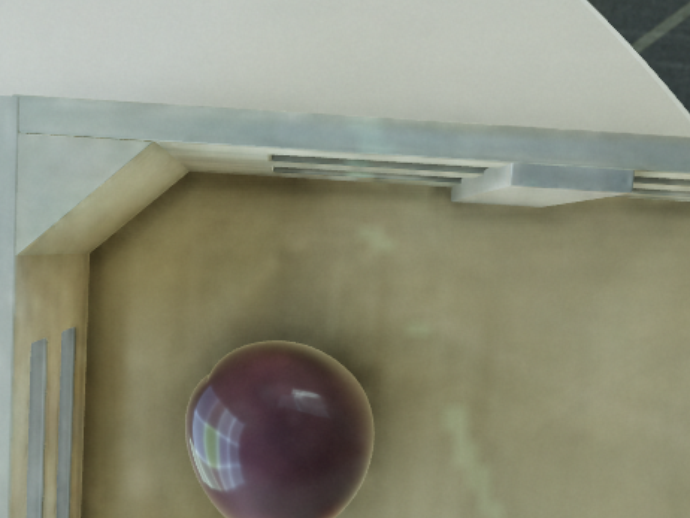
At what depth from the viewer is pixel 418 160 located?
0.467ft

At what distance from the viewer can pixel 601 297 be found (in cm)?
19.6

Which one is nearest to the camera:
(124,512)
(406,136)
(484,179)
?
(406,136)

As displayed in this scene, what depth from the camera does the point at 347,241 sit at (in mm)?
187

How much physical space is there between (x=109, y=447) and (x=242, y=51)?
0.458ft

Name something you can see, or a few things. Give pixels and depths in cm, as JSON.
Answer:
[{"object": "dark purple plum", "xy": [251, 426], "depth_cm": 13.7}]

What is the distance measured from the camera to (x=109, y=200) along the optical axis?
14.5 centimetres

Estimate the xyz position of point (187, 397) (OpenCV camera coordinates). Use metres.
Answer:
(-0.053, 0.047, 0.182)

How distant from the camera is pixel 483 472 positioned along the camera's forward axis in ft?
0.633

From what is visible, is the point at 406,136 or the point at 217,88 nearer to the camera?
the point at 406,136

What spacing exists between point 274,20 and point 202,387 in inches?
4.77

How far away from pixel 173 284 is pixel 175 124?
0.066 m

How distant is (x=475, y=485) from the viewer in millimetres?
193

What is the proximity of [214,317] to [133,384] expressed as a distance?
0.035m

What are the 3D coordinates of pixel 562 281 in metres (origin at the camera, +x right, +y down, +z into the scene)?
(0.072, 0.008, 0.194)

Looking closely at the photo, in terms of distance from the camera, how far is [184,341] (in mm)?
182

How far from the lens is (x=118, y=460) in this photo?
0.180 metres
